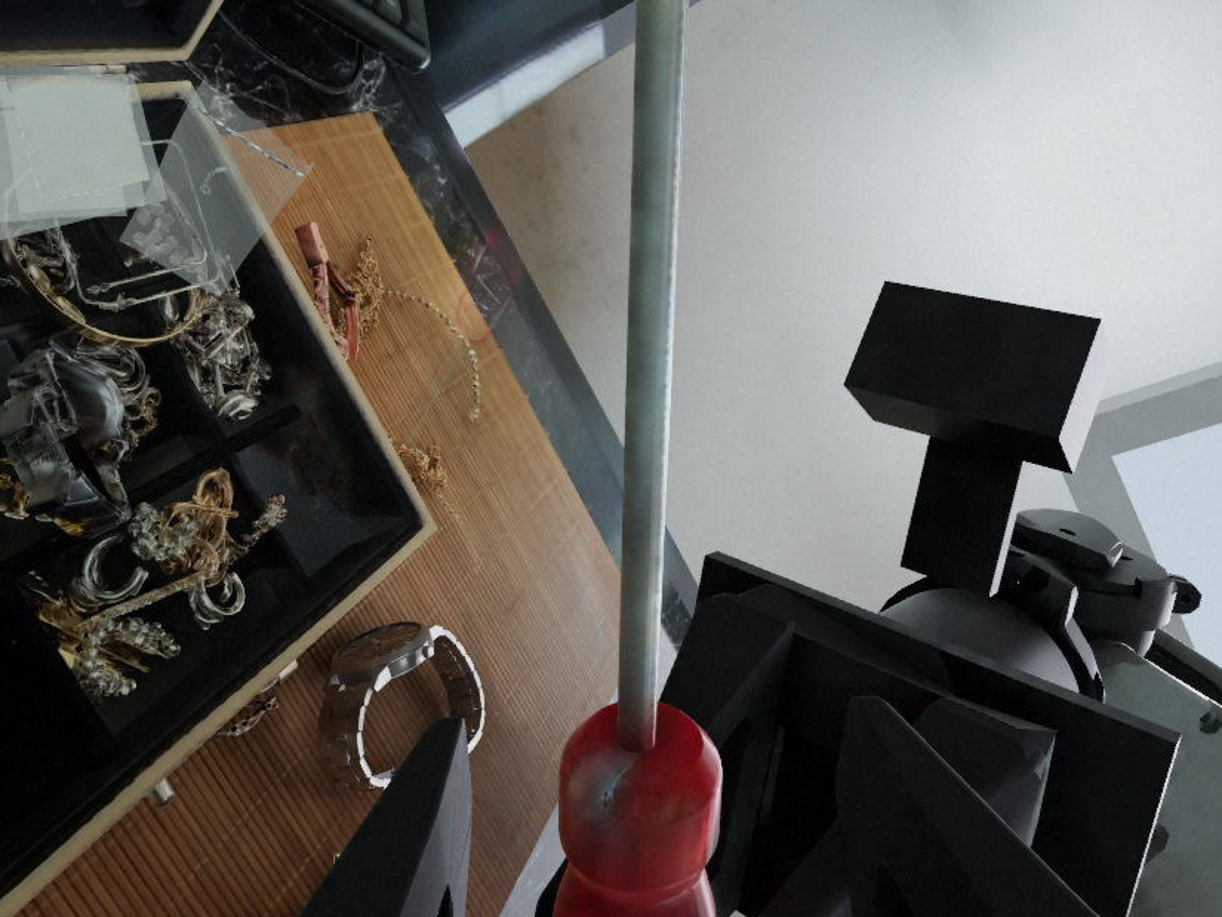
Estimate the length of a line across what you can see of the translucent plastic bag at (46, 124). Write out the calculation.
True span ≈ 4.5 cm
Edge pixels: (39, 66), (59, 226)
Span in pixels = √((59 - 39)² + (226 - 66)²) = 161 px
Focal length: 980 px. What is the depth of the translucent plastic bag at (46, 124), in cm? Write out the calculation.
Distance from the camera = focal length × true span / span in pixels = 980 × 4.5 / 161 = 27.4 cm
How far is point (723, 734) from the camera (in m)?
0.181
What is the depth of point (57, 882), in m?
0.250
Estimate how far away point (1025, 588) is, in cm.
25.3
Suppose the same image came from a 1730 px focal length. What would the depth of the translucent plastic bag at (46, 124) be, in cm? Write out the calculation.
Distance from the camera = focal length × true span / span in pixels = 1730 × 4.5 / 161 = 48.4 cm
